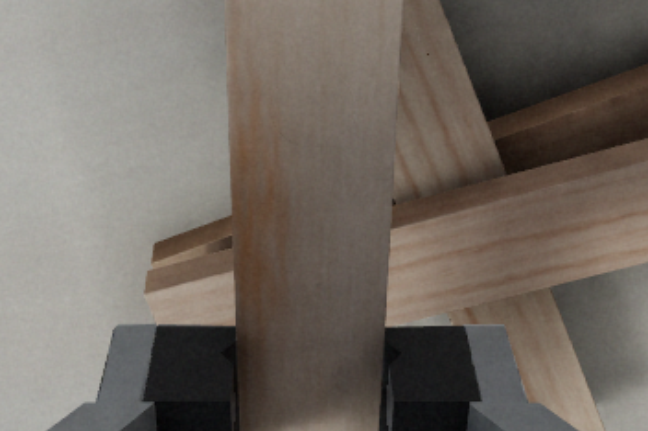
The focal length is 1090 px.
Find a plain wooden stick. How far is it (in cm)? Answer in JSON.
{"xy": [295, 43], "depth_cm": 10.8}
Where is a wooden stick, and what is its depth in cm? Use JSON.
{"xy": [540, 249], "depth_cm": 16.7}
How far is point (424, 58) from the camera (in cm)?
15.8
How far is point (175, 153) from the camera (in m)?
0.18
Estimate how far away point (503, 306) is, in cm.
18.3
